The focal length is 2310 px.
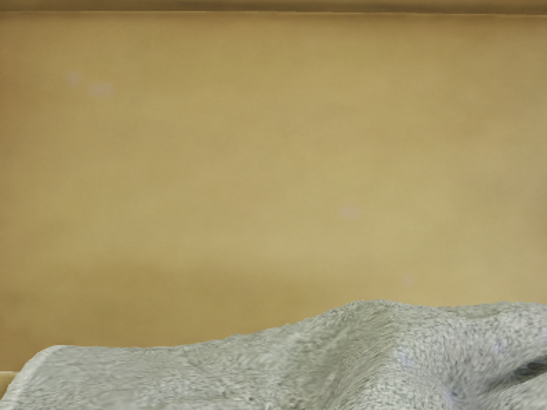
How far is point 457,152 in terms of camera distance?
161.3 centimetres

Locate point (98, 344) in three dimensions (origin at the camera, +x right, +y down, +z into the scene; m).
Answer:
(-0.115, 0.092, 1.522)

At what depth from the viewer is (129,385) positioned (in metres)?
1.17

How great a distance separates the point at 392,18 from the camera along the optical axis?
1724mm

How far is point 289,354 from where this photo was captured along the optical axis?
3.884 ft

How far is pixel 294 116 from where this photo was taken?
164.9 centimetres

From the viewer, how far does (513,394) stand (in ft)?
3.83

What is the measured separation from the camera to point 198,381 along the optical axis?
3.803 feet

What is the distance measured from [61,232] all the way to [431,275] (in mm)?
259

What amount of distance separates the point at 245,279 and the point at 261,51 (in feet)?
0.75

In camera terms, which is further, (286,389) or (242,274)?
(242,274)

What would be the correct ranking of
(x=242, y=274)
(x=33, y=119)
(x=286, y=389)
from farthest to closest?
(x=33, y=119) → (x=242, y=274) → (x=286, y=389)

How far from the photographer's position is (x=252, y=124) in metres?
1.65

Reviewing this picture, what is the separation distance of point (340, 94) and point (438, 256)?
172 millimetres

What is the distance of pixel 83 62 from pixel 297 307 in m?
0.30

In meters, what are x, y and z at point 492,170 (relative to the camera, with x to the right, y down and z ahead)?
(0.152, -0.024, 1.600)

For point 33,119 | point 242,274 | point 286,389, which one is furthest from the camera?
point 33,119

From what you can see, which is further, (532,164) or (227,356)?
(532,164)

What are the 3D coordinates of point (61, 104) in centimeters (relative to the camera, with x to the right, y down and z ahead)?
(-15.4, -7.3, 168.7)

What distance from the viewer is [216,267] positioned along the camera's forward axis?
1556 mm

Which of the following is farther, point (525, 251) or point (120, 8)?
point (120, 8)

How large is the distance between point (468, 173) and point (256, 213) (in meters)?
0.15

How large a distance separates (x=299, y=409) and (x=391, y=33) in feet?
2.03
